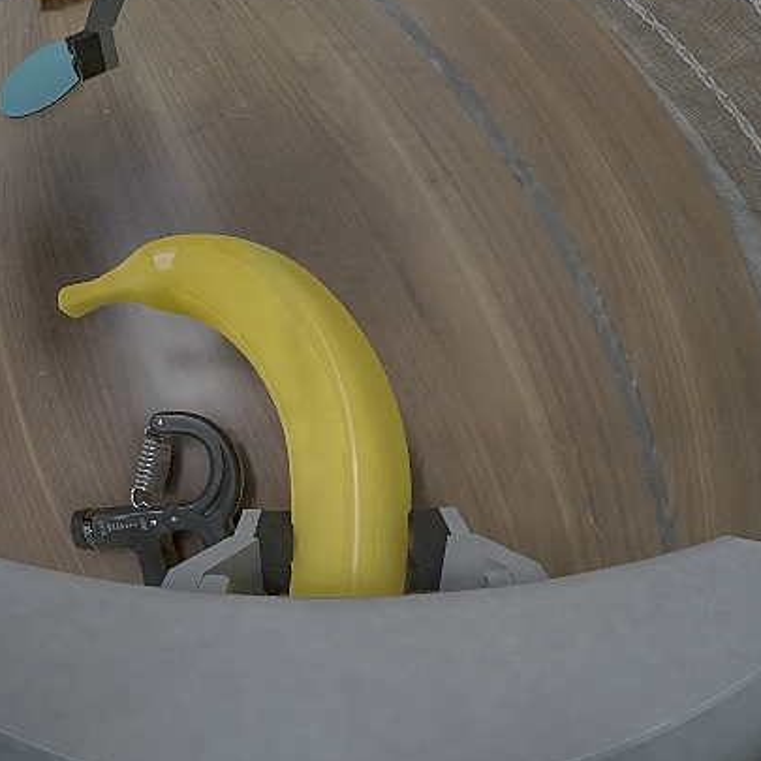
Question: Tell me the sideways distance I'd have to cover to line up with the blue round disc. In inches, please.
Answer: 9.3 in left

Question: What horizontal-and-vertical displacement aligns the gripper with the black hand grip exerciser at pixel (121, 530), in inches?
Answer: 4.4 in left / 1.9 in down

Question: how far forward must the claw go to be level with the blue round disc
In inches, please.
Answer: About 6.4 in

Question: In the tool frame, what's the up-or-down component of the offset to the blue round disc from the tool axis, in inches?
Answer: 9.4 in up

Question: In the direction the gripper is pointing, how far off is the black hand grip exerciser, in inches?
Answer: About 2.5 in

